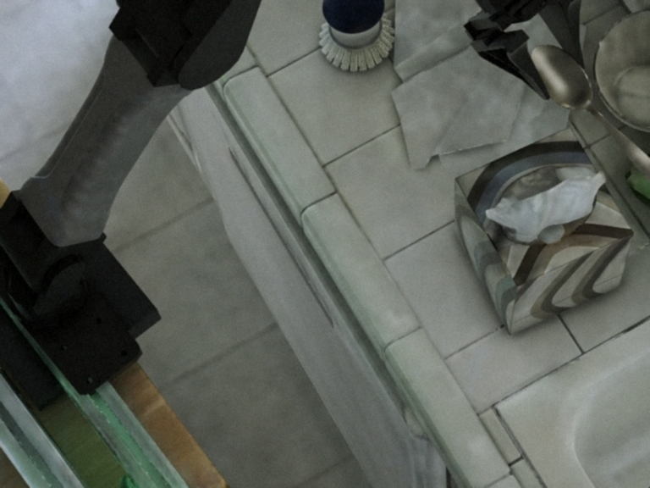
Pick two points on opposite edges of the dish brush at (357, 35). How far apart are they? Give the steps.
Physical size: about 7.0 cm
Edge pixels: (319, 35), (391, 35)
Size in pixels = 391 - 319 = 72 px
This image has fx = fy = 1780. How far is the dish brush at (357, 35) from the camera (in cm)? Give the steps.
Distance from the camera = focal length * physical size / size in pixels = 1780 * 7.0 / 72 = 173.1 cm
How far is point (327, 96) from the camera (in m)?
1.712
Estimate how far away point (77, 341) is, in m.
1.609
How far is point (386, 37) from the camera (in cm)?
171.8
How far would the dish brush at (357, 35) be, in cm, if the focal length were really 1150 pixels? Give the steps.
Distance from the camera = focal length * physical size / size in pixels = 1150 * 7.0 / 72 = 111.8 cm
